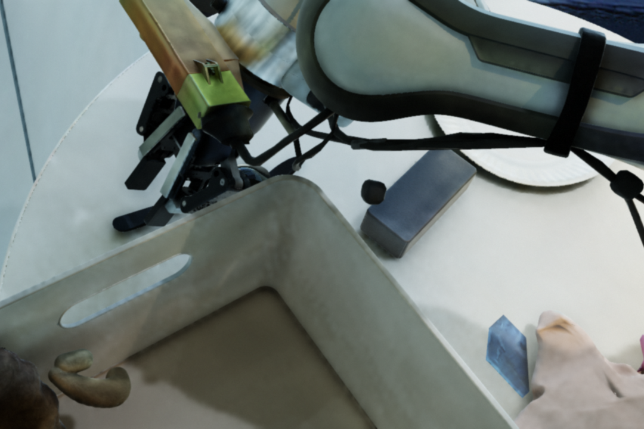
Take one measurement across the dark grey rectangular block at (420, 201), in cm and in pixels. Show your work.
Physical size: about 5.5 cm
Edge pixels: (398, 180), (438, 218)
Apparent size = sqrt((438 - 398)^2 + (218 - 180)^2) = 55 px
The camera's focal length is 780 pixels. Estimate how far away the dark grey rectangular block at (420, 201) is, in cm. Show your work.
Distance from the camera = focal length * physical size / apparent size = 780 * 5.5 / 55 = 78.0 cm
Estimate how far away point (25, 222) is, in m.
0.688
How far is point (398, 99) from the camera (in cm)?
45.3
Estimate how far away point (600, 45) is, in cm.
41.7
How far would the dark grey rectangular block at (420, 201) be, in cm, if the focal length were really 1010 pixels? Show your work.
Distance from the camera = focal length * physical size / apparent size = 1010 * 5.5 / 55 = 101.0 cm
